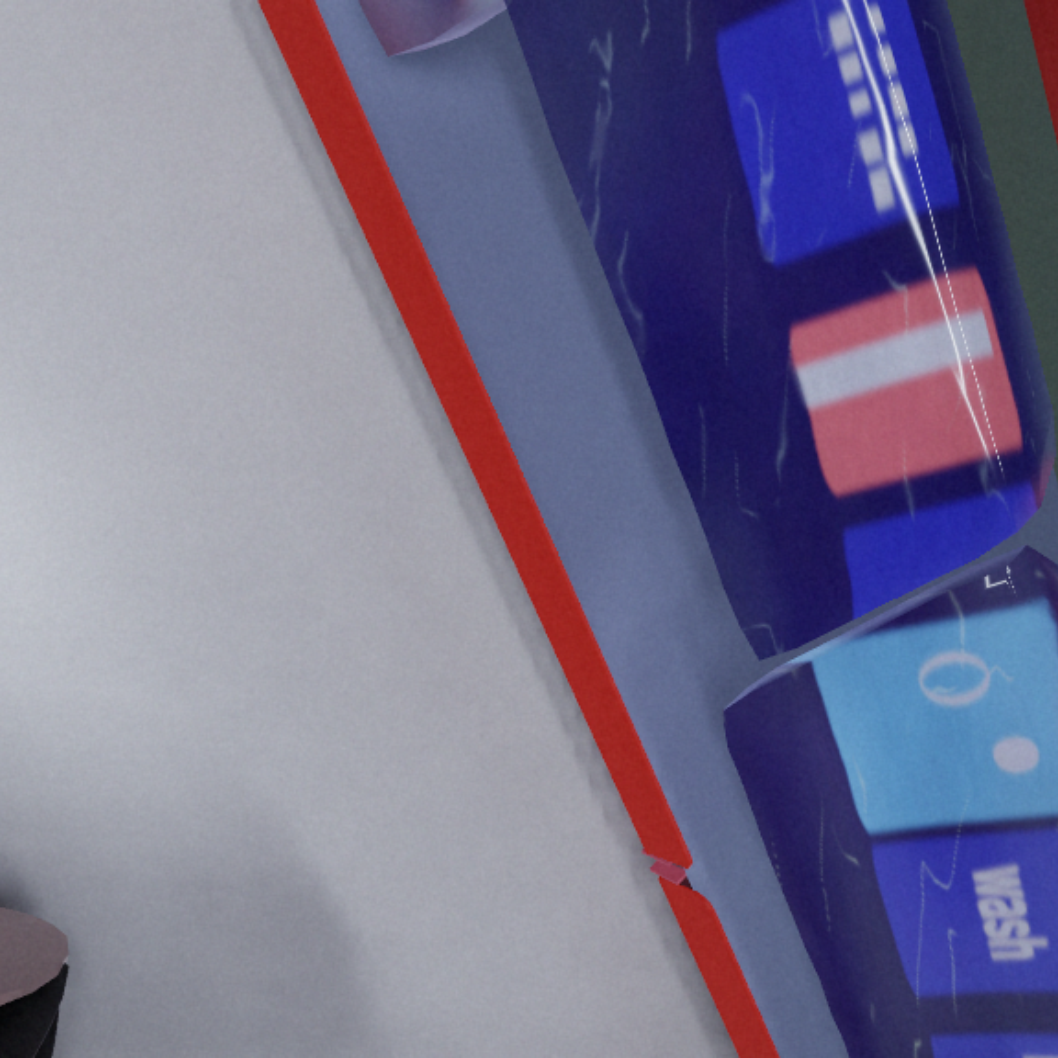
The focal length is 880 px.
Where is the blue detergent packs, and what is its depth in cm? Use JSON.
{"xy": [950, 908], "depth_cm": 51.9}
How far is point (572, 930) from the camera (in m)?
0.616
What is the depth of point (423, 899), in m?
0.548
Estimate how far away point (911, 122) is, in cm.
33.7
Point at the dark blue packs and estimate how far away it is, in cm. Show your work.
Position in the image: (838, 469)
Edge pixels: (628, 332), (998, 202)
Size in pixels = sqrt((998 - 628)^2 + (332 - 202)^2) = 392 px
Actual size ≈ 16.7 cm
Distance from the camera = focal length * actual size / size in pixels = 880 * 16.7 / 392 = 37.5 cm
